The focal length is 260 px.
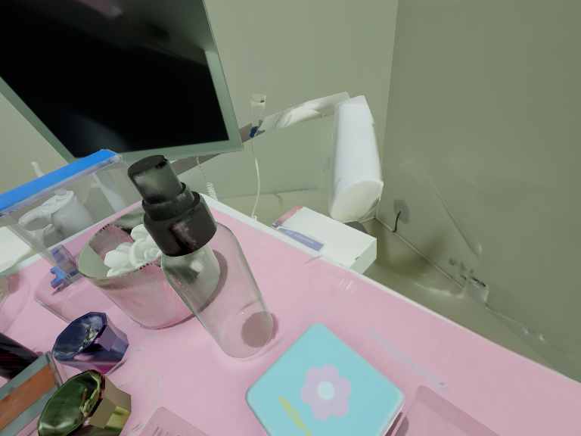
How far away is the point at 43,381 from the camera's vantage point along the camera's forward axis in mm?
163

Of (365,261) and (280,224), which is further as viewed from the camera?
(280,224)

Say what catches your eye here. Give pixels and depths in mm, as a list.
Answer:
- light blue square box (346, 387): 104 mm
- small blue cup (113, 342): 166 mm
- clear pump spray bottle (225, 272): 113 mm
- cotton pellet (139, 246): 185 mm

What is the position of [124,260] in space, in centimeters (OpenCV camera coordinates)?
(-11.7, 3.0, 18.3)

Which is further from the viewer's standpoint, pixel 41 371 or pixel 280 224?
pixel 280 224

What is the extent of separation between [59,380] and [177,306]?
0.081 m

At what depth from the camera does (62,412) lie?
13.2 cm

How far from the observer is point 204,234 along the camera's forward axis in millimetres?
106

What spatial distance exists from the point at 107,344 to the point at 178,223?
123 mm

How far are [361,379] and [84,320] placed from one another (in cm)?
17.5

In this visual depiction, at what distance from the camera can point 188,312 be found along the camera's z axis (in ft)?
0.602

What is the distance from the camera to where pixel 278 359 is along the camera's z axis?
0.117 meters

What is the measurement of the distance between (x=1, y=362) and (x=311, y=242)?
0.742ft

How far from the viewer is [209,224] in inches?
4.25

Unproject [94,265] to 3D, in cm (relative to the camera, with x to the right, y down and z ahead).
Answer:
(-13.5, 3.3, 17.8)

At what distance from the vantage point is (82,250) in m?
0.173

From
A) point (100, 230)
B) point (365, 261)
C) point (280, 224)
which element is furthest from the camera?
point (280, 224)

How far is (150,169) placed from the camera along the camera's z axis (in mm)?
88
